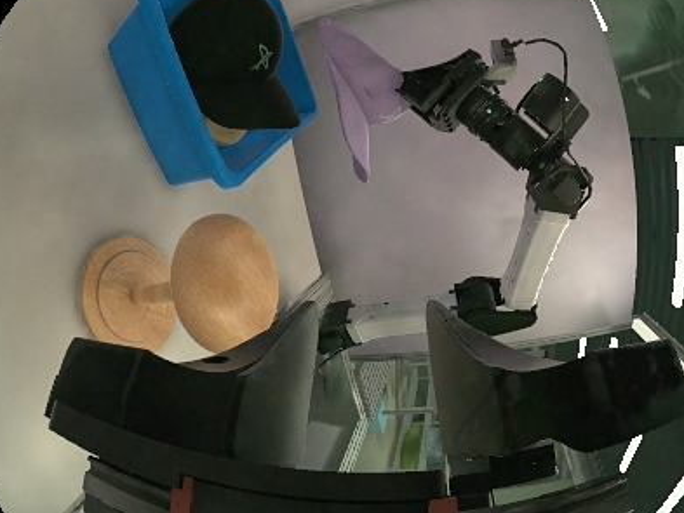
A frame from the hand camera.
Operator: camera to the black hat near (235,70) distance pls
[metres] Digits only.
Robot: 0.339
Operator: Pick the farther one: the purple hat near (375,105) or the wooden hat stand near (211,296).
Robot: purple hat
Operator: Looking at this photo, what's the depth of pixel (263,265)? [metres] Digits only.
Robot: 0.258
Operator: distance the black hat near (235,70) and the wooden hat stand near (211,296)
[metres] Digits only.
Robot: 0.305
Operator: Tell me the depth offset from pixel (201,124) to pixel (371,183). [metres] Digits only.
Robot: 0.498
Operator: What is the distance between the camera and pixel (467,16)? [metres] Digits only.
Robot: 0.594
